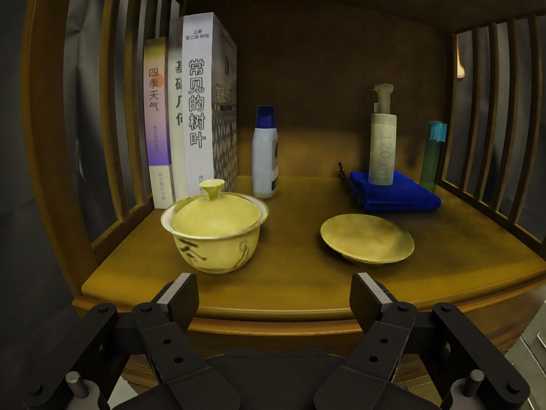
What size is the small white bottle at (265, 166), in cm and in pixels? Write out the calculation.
Real span: about 10.3 cm
Endpoints: (265, 128), (265, 199)
Apparent span = 199 - 128 = 71 px
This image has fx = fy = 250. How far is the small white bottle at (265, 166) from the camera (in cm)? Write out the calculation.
Distance from the camera = focal length * real span / apparent span = 250 * 10.3 / 71 = 36.3 cm
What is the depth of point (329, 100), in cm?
42.5
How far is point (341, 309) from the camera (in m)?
0.165
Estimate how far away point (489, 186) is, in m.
0.795
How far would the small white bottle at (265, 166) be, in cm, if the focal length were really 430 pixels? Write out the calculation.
Distance from the camera = focal length * real span / apparent span = 430 * 10.3 / 71 = 62.4 cm
